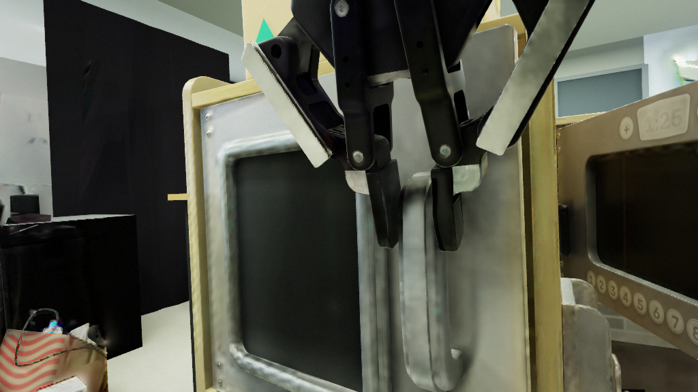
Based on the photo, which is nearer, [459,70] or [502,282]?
[459,70]

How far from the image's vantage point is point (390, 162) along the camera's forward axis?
0.550 feet

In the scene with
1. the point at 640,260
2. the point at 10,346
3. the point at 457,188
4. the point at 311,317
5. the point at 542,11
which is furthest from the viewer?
the point at 10,346

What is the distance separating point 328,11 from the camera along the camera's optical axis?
14.1 cm

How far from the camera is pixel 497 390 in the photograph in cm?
17.4

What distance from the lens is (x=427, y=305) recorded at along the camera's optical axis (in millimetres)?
158

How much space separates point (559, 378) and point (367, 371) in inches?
3.87

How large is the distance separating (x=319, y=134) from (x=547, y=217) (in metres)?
0.122

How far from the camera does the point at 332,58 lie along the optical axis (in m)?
0.147

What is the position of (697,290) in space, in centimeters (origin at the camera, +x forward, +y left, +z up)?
(21.7, -20.8, -5.7)

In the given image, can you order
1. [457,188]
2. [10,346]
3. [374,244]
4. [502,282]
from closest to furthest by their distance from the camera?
[457,188] < [502,282] < [374,244] < [10,346]

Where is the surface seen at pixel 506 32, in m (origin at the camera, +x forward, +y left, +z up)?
(0.167, -0.072, 0.075)

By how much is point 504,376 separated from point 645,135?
0.636 ft

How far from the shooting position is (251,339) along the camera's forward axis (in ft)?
0.914

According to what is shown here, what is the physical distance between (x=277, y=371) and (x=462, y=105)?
21.3cm

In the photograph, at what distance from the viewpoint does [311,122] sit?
159 mm

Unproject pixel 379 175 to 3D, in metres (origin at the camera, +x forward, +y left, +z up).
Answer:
(0.156, -0.013, 0.009)

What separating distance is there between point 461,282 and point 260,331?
16.3 cm

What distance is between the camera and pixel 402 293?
167 mm

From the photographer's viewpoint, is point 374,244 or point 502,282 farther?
point 374,244

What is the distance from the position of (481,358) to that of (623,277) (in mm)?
175

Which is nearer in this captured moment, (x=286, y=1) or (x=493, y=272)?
(x=493, y=272)

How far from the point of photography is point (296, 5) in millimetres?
147
